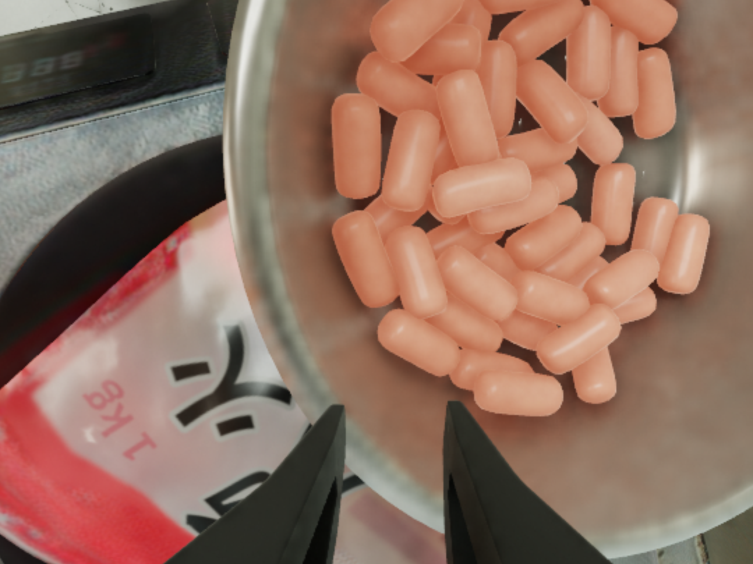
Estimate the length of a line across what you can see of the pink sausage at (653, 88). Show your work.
Real size ≈ 4.0 cm
Edge pixels: (653, 47), (653, 137)
Size in the image = 137 − 47 = 90 px
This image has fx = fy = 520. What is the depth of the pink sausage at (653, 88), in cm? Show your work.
Distance = focal length × real size / size in the image = 520 × 4.0 / 90 = 23.1 cm
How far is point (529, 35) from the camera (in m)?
0.216
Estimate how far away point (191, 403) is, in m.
0.183
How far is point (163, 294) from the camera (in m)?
0.183
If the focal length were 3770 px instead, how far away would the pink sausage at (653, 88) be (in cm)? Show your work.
Distance = focal length × real size / size in the image = 3770 × 4.0 / 90 = 167.6 cm
